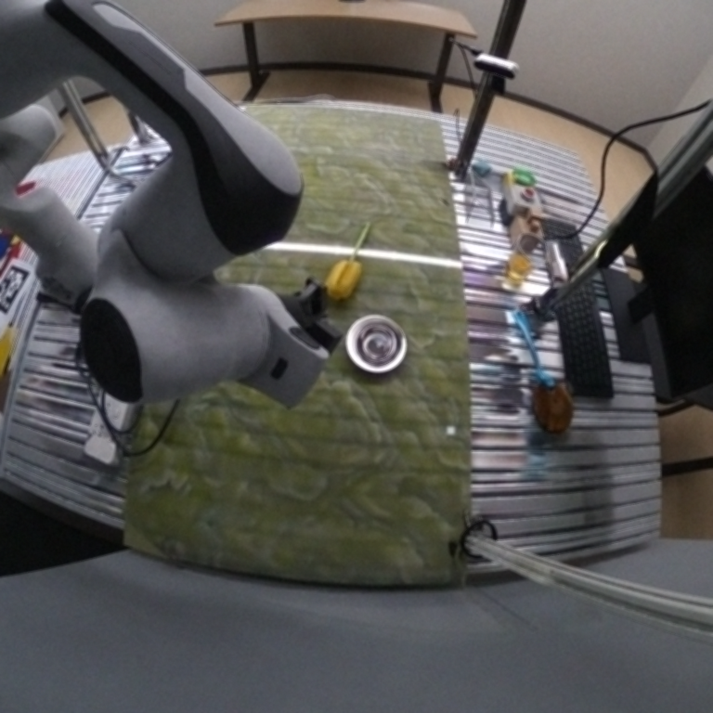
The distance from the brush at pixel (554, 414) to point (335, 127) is 0.90 meters.
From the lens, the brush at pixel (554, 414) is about 0.55 meters away.
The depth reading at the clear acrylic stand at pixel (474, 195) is 0.64 meters.
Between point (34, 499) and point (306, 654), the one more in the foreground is point (306, 654).
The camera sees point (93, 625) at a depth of 0.20 meters.
